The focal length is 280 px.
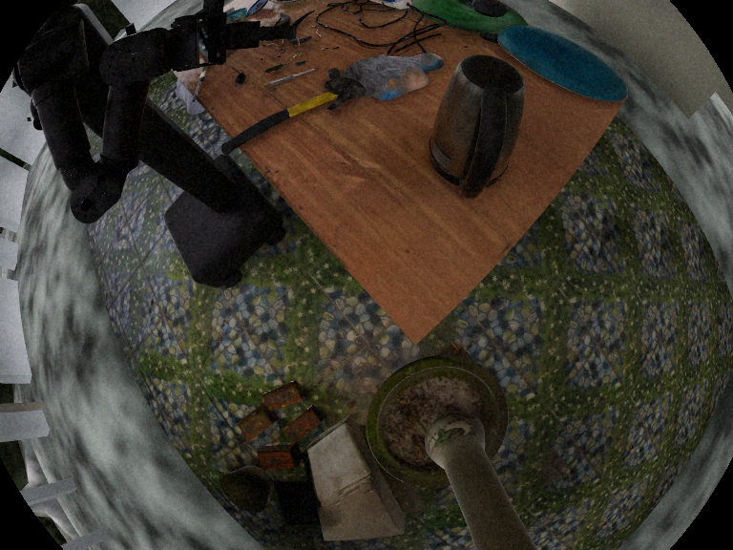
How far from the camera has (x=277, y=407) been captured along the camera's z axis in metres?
1.07

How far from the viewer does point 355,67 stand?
0.51 m

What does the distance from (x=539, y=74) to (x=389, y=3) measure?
1.597 ft

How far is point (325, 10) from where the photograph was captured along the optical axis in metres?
0.63

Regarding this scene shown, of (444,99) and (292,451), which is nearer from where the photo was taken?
(444,99)

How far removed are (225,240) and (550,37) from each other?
1.29m

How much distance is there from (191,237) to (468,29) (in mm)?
1248

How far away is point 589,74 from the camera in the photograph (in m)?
0.43

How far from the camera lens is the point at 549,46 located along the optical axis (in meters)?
0.46

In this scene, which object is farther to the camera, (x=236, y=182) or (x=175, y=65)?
(x=236, y=182)

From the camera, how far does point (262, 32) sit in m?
0.34

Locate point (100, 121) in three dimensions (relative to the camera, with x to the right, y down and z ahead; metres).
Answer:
(-0.638, -0.368, 0.386)

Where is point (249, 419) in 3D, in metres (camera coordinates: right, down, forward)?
(-0.511, 0.632, 1.048)

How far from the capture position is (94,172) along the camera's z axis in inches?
11.35

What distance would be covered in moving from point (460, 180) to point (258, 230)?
2.825ft

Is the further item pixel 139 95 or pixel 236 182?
pixel 236 182

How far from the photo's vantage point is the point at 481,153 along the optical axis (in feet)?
0.96

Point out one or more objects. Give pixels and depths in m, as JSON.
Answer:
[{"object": "hammer", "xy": [345, 89], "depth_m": 0.504}, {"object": "blue disc", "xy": [524, 42], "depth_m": 0.470}, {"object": "grey rag", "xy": [375, 75], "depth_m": 0.498}, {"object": "brick", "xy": [280, 451], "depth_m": 0.992}, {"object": "dark grey kettle", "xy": [479, 112], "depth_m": 0.296}]
